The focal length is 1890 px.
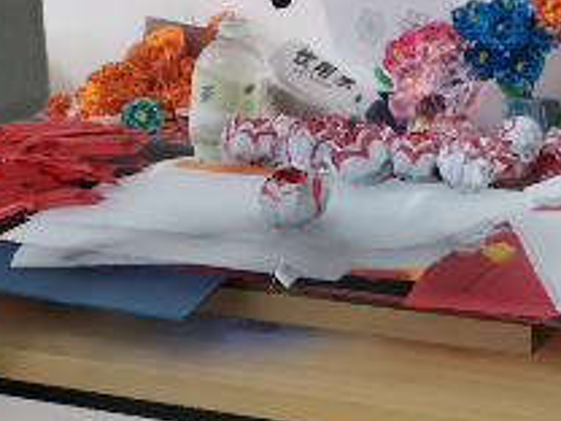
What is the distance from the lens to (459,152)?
1563 mm

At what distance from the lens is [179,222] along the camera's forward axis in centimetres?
153.1

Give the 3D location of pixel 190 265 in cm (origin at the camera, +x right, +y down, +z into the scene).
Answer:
(-6.8, 4.2, 143.6)

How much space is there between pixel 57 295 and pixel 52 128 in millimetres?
288

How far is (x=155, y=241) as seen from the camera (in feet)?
4.888

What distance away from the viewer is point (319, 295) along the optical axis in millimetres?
1405

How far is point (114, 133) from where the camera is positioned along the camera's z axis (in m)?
1.651

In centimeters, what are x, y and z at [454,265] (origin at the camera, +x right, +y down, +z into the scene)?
(12.8, 4.1, 138.8)

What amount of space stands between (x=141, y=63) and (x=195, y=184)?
31.1 centimetres

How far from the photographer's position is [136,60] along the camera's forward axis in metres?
1.909

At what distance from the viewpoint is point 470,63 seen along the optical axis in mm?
1734

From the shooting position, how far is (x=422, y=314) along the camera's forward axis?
135.8 centimetres

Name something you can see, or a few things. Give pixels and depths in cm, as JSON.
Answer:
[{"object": "pink purple flowers", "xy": [454, 71], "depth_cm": 171.9}, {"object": "paper flower", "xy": [249, 133], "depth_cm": 165.5}]
